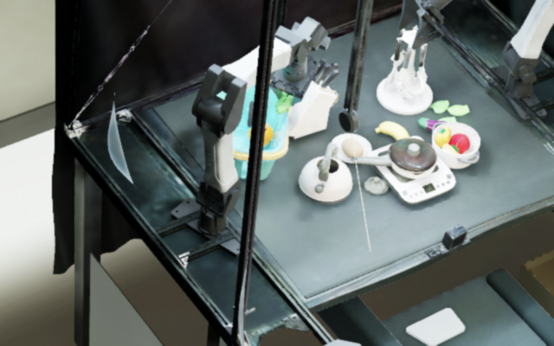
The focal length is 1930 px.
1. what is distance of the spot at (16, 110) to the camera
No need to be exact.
Around 5.6m
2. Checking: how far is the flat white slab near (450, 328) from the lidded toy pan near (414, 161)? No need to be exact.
Around 0.4m
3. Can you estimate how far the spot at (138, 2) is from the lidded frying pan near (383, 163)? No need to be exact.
Around 0.7m
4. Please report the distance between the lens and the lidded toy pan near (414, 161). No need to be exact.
Around 4.5m
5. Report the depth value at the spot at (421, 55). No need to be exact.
Around 4.7m
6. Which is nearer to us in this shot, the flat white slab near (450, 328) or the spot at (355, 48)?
The spot at (355, 48)
